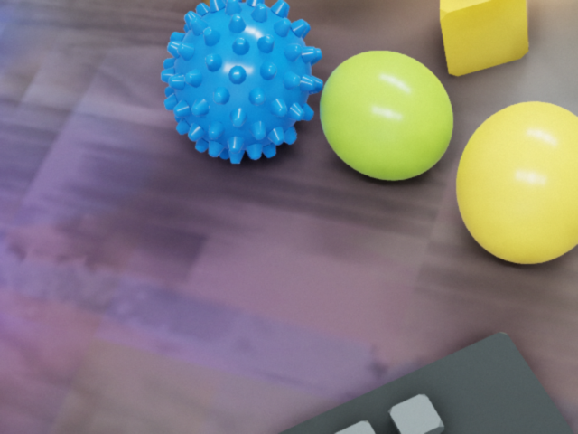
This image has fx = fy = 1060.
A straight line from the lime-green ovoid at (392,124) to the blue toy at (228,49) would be 6.0 cm long.
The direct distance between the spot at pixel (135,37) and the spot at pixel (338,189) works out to 11.9 cm.
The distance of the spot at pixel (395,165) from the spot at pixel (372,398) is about 7.8 cm.
